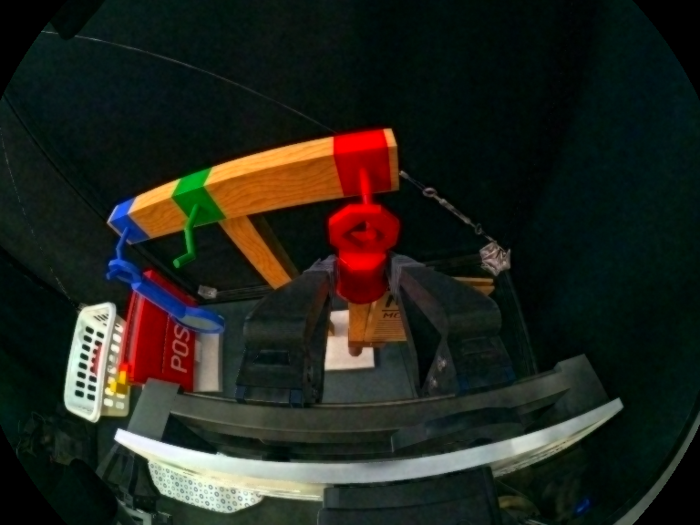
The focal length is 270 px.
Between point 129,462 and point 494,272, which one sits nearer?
point 129,462

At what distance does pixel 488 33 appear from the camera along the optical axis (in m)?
0.154

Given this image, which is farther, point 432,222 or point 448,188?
point 432,222

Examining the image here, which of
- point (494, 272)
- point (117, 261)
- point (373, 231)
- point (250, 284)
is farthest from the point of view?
point (250, 284)

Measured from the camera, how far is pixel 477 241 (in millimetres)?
432

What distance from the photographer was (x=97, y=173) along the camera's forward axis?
0.229m

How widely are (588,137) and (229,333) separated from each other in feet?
2.058

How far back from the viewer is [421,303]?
0.315ft

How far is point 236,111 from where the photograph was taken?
216 mm

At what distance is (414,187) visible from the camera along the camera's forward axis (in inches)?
12.71

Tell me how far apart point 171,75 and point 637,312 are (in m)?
0.492

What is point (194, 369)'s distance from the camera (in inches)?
16.65

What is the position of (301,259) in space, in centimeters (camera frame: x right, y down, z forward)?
(-8.2, -0.5, 44.1)

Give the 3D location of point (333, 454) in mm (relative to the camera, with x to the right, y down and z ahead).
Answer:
(-5, 61, 70)

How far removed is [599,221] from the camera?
185mm

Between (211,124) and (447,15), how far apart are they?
9.73 inches

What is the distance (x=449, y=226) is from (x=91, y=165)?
0.534 metres
